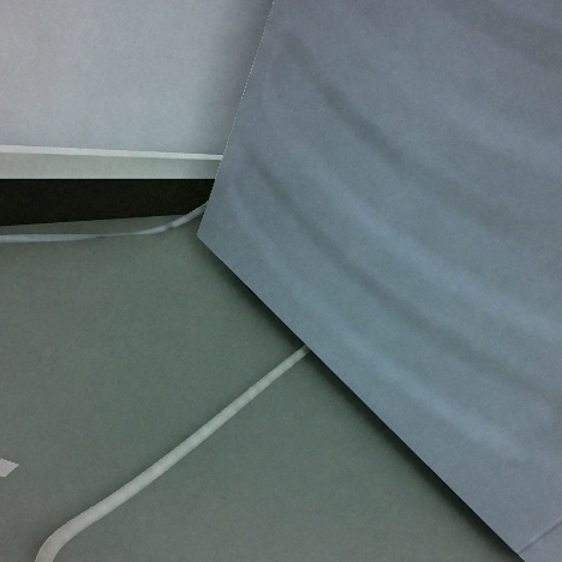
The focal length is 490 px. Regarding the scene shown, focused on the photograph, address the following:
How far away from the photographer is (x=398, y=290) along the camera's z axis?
0.372 m

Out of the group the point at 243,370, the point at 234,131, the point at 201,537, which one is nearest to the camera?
the point at 201,537

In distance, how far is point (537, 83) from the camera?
11.69 inches

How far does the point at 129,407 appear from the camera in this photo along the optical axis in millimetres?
339

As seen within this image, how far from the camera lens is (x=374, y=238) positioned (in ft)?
1.249

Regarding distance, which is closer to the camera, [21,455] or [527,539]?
[21,455]

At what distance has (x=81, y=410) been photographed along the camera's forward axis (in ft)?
1.060

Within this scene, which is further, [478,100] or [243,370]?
[243,370]

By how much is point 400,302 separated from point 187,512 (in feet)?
0.693

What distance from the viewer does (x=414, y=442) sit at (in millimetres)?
380

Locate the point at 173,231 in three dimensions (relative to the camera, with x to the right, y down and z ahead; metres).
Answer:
(-0.122, -0.055, 0.561)

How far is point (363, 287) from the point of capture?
39.6cm

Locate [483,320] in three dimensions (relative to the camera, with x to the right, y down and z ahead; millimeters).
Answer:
(137, 27, 332)

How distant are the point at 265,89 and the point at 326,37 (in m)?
0.070

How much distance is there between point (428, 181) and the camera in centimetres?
34.8

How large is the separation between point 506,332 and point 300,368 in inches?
7.32

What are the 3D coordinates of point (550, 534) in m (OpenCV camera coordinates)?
(0.182, 0.172, 0.319)

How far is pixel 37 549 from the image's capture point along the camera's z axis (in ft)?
0.801

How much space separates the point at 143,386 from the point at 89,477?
0.278 feet

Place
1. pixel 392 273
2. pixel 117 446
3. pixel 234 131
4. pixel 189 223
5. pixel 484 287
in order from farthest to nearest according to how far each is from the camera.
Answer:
1. pixel 189 223
2. pixel 234 131
3. pixel 392 273
4. pixel 484 287
5. pixel 117 446

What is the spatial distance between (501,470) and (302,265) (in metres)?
0.224

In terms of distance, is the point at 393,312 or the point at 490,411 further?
the point at 393,312

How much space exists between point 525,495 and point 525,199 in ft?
0.651
